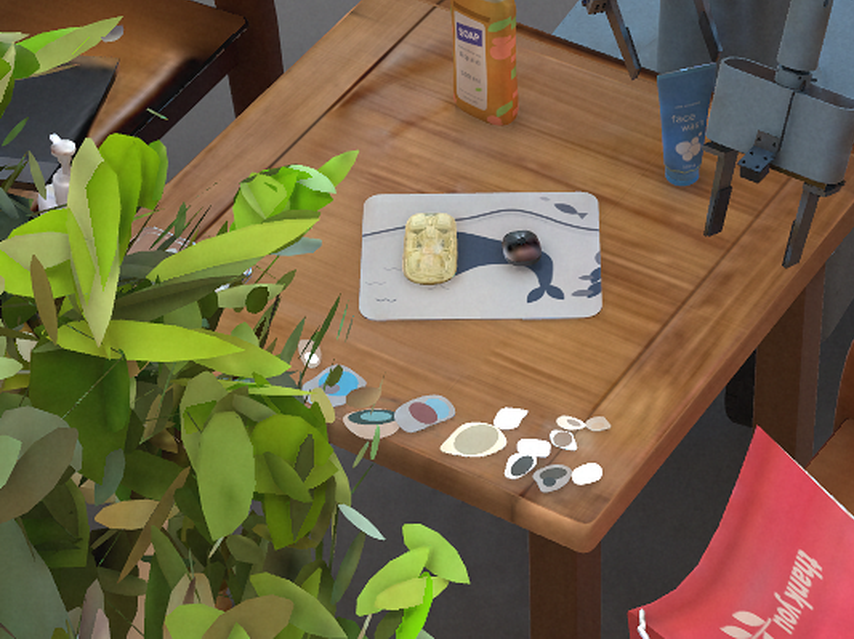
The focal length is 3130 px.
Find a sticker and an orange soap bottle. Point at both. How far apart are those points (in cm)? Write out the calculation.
Sticker: at (479, 444), depth ≈ 324.8 cm
Orange soap bottle: at (473, 88), depth ≈ 362.3 cm
Difference in the image plane ≈ 39.7 cm
Depth difference = 362.3 − 324.8 = 37.5 cm
Total distance = √(difference in the image plane² + depth difference²) = √(39.7² + 37.5²) = 54.6 cm
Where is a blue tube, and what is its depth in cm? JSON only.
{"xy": [681, 112], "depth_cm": 348.7}
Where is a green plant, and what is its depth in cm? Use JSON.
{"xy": [85, 415], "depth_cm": 250.2}
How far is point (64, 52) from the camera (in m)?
2.80
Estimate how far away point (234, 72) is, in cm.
415.5
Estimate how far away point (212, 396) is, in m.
2.57
